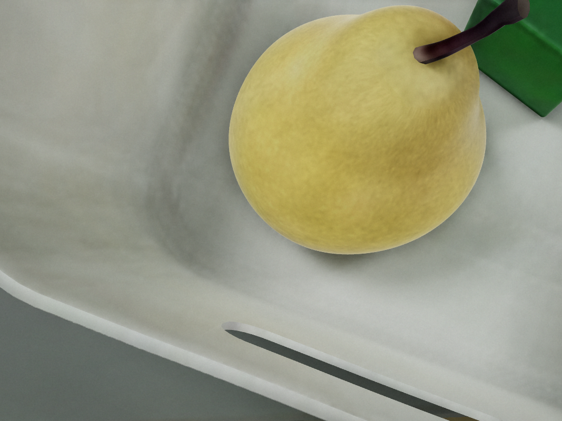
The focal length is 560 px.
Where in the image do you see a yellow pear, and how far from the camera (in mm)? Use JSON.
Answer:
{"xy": [351, 139], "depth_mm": 125}

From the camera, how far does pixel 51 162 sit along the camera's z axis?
14.2 cm

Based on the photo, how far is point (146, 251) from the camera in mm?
171

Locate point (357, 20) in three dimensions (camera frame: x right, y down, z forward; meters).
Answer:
(0.017, -0.042, 0.123)

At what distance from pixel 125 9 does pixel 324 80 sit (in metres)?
0.067

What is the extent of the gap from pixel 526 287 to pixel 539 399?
36 mm

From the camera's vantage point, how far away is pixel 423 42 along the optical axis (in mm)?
113

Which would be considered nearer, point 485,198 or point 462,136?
point 462,136

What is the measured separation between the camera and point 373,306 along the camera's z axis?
0.186 m

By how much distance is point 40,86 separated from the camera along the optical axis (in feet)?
0.445

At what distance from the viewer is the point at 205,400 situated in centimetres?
19.0

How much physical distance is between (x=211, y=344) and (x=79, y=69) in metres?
0.084

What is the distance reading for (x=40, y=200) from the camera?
0.134 meters

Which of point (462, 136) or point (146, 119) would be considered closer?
point (462, 136)

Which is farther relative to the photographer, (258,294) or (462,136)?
(258,294)

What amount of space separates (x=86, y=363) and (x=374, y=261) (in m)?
0.106

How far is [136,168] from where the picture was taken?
185 millimetres

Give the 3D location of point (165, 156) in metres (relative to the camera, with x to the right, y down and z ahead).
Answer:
(-0.041, -0.019, 0.198)
